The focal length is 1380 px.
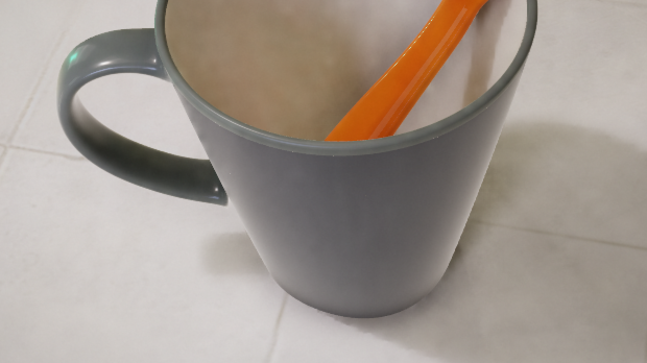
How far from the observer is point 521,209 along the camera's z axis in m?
0.442

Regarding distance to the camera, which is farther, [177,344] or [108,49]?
[177,344]

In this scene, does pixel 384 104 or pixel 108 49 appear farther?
pixel 384 104

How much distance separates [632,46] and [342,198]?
0.180 meters

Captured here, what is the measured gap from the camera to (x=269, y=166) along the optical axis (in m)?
0.342

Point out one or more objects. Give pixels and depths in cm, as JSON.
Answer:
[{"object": "orange spoon", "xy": [411, 66], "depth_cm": 38.8}]

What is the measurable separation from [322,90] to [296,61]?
1.5cm

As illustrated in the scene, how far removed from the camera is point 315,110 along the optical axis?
17.11 inches

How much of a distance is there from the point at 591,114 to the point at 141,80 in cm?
15.6

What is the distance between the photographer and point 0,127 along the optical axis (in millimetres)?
474

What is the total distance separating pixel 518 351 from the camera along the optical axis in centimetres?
40.8

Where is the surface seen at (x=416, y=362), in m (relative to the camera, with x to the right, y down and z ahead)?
(0.028, 0.053, 0.407)

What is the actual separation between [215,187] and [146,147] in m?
0.023

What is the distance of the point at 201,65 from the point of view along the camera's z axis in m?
0.385

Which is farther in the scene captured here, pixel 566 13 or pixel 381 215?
pixel 566 13

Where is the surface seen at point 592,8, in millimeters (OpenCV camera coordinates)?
(97, -62, 498)

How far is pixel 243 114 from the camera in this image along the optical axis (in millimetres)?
412

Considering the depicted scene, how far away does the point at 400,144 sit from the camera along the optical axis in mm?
328
